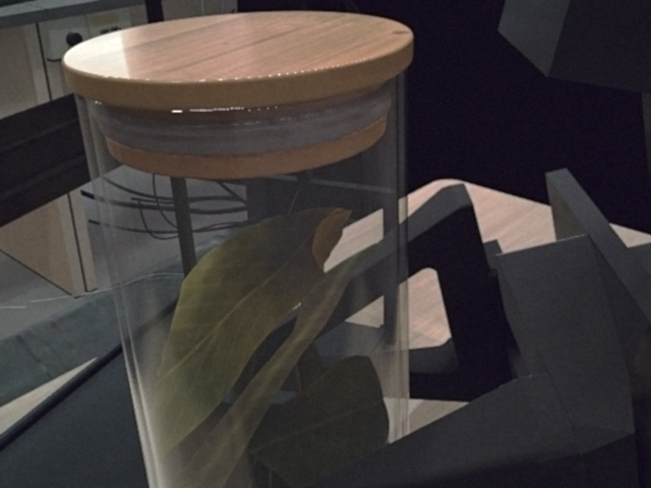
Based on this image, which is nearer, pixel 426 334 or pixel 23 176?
pixel 23 176

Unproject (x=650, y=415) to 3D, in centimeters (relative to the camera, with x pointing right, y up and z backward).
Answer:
(6.9, -3.6, -16.5)

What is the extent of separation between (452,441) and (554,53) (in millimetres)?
71

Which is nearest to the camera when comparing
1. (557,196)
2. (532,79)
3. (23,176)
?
(557,196)

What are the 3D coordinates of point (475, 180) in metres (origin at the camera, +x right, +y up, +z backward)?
(0.349, 0.148, -1.803)

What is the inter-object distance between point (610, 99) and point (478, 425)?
1.516 m

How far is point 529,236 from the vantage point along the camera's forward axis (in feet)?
2.700

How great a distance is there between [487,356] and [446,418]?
0.084 metres

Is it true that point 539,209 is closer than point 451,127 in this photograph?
Yes

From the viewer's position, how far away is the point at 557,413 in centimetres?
13.2

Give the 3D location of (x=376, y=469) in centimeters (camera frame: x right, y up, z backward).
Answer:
(1.0, -4.3, -14.8)

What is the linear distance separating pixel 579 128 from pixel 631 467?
5.094ft

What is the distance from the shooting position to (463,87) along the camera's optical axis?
5.693 ft

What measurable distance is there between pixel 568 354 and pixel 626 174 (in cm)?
153.3

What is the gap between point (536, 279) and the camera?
0.569 ft

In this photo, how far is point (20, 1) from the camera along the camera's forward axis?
1.076 ft

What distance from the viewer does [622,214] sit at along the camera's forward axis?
1601mm

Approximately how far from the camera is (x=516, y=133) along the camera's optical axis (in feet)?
5.558

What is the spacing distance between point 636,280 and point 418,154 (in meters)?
1.788

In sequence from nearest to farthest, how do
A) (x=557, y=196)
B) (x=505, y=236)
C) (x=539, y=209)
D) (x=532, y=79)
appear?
(x=557, y=196)
(x=505, y=236)
(x=539, y=209)
(x=532, y=79)

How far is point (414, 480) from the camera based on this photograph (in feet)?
0.460

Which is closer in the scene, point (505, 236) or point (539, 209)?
point (505, 236)

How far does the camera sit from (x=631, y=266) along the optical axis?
16.6 cm
